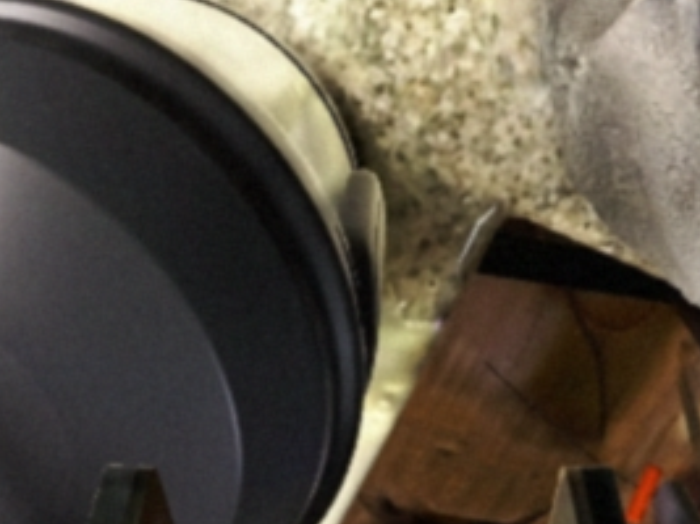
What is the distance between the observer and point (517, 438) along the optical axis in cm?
153.2

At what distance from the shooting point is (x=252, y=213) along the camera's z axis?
0.231m

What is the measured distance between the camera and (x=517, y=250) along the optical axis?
1277 mm

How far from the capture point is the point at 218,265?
0.737ft

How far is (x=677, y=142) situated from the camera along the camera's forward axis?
34.6 cm

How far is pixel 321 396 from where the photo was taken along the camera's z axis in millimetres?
255

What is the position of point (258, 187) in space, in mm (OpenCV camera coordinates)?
(-28, -23, 238)

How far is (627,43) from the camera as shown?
1.138 feet

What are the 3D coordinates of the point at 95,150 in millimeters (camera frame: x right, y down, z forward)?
(-73, -32, 211)

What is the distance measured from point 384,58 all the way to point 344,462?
0.237 metres

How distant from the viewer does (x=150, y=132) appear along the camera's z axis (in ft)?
0.718

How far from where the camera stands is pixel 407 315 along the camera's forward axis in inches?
19.08

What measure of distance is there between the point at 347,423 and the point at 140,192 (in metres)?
0.114

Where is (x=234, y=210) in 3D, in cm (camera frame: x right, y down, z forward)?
(-3.4, -1.5, 22.8)

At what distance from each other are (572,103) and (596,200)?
60 millimetres
